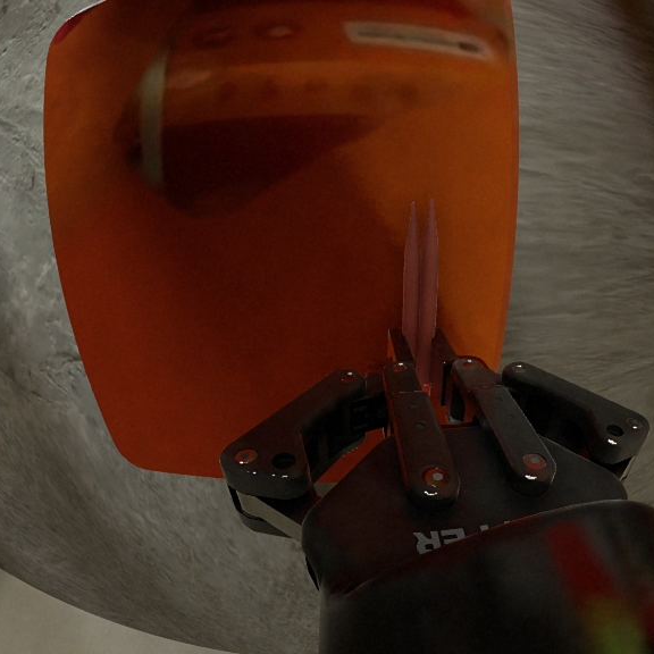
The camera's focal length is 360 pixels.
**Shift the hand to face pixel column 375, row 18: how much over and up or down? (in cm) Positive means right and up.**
[-1.9, 16.0]

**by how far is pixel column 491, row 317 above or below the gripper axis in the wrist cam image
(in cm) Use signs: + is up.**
1.0

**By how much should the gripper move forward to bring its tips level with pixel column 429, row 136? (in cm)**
1.3

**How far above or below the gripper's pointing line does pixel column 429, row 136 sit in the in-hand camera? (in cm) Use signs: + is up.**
10.0

